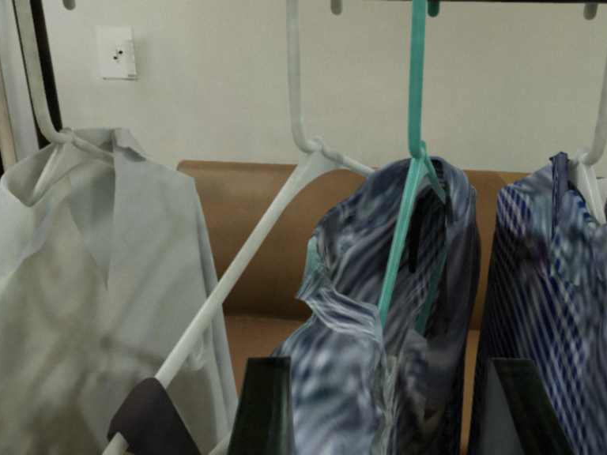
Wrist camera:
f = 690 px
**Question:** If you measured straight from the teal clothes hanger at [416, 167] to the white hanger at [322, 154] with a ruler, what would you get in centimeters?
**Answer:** 5.6 cm.

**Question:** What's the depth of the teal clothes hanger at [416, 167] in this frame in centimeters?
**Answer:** 36.1 cm.

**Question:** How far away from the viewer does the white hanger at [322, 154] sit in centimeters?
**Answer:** 38.7 cm.

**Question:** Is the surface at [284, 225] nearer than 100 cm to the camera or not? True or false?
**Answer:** False.

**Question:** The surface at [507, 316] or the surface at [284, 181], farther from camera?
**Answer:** The surface at [284, 181].

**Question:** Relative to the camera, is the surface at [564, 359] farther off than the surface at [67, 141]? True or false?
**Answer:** False.

